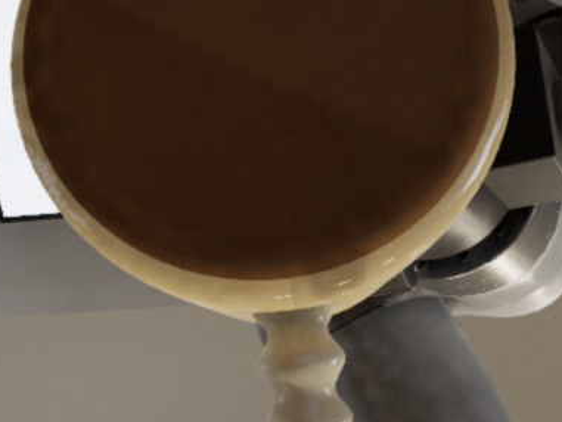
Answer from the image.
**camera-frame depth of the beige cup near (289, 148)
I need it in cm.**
16.5 cm.

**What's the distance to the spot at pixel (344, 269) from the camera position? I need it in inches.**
6.3 in.

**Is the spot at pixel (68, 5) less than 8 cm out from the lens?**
Nope.

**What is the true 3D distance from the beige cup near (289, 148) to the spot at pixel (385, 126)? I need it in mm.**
17 mm.

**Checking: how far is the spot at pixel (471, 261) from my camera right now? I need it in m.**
0.384 m.

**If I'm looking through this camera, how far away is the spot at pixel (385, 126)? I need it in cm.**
16.5 cm.

